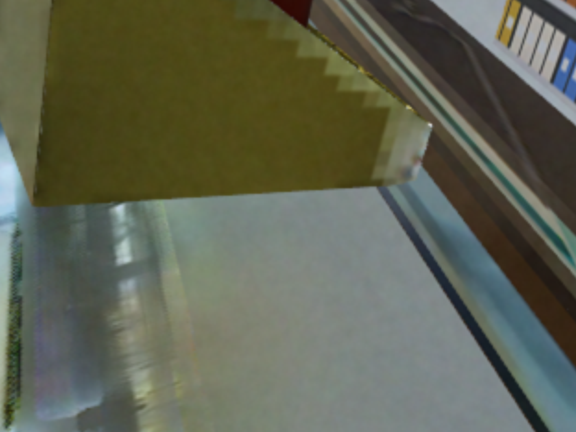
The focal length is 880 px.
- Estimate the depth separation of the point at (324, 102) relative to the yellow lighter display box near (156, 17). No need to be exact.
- Looks like 4 cm.
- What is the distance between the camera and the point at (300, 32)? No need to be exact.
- I'd estimate 23 cm.
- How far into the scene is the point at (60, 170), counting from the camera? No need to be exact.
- Estimated at 22 cm.
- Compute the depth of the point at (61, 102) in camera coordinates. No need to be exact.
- Around 21 cm.
